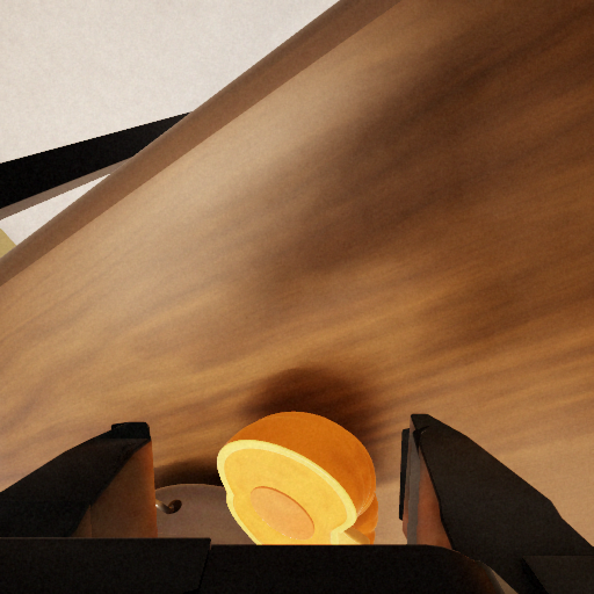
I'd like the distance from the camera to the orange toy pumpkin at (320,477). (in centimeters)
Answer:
around 10.3 cm
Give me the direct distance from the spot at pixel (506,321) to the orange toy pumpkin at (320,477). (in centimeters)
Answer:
around 6.2 cm
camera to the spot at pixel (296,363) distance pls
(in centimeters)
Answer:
around 12.6 cm
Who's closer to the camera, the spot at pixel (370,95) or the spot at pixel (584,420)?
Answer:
the spot at pixel (370,95)
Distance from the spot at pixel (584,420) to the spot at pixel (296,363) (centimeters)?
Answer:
around 8.5 cm
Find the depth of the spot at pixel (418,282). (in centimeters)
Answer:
around 10.7 cm
